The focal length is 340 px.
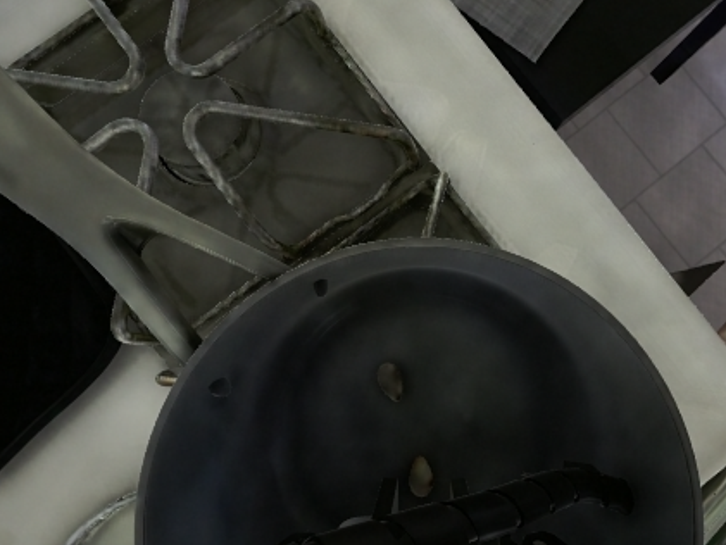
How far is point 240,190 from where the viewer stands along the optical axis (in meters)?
0.271

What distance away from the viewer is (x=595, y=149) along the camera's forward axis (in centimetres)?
104.2

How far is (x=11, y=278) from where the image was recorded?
0.887ft

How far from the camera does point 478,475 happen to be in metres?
0.167

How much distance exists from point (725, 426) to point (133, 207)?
1.034ft

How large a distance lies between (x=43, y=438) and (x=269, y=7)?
13.26 inches

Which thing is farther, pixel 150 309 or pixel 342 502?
pixel 342 502

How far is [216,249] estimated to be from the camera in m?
0.113

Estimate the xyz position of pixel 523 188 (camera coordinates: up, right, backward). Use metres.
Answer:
(0.056, 0.111, -0.214)

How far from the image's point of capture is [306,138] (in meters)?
0.269

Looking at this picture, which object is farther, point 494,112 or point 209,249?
point 494,112

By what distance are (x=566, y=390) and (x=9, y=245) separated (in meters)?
0.354

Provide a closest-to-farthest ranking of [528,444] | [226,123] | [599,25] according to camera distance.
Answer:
[528,444] < [226,123] < [599,25]

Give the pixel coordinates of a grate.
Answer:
(440, 188)

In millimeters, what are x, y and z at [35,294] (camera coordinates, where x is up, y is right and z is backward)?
(-16, -202, -266)

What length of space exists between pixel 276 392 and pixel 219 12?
284 millimetres

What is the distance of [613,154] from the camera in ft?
3.374

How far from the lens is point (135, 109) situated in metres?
0.296
